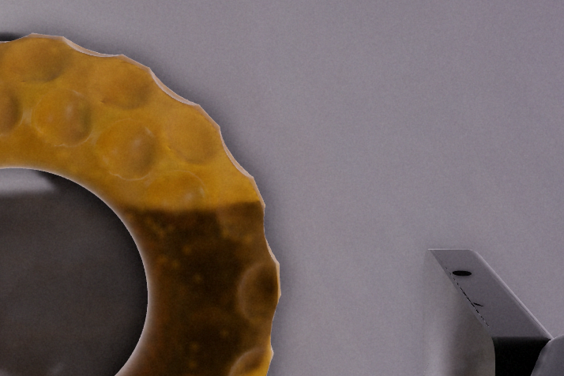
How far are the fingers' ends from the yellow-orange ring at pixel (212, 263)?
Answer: Approximately 2.6 centimeters
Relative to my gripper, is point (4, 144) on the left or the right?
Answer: Left
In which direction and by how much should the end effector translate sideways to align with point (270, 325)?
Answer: Right by 1.1 centimeters
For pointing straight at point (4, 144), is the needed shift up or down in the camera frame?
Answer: Up
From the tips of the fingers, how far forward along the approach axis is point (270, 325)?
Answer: Approximately 3.0 centimeters
